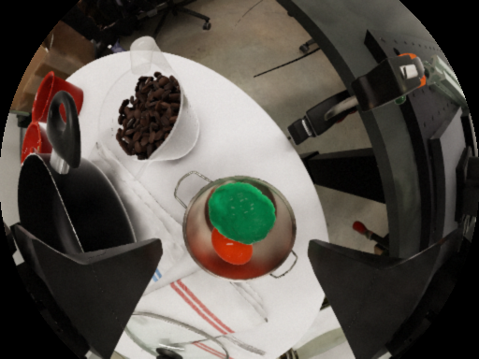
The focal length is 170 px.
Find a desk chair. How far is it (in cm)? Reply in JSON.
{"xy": [174, 6], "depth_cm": 64.0}
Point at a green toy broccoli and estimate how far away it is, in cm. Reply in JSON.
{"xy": [250, 207], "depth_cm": 11.4}
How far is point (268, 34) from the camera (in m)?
0.804
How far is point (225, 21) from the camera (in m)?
0.791
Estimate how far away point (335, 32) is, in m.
0.074
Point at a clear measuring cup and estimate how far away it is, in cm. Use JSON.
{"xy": [141, 64], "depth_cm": 9.3}
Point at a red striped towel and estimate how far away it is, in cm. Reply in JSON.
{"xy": [226, 308], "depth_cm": 19.6}
